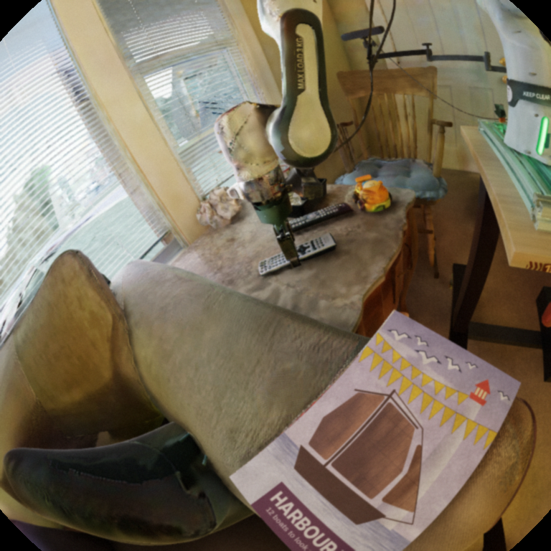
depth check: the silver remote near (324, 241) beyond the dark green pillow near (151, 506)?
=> Yes.
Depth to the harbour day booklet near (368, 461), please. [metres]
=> About 0.149 meters.
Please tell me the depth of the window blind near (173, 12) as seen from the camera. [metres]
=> About 0.525 meters.
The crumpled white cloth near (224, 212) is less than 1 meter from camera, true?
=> Yes.
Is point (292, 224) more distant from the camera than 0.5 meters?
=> Yes.
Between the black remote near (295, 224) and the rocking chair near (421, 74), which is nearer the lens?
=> The black remote.
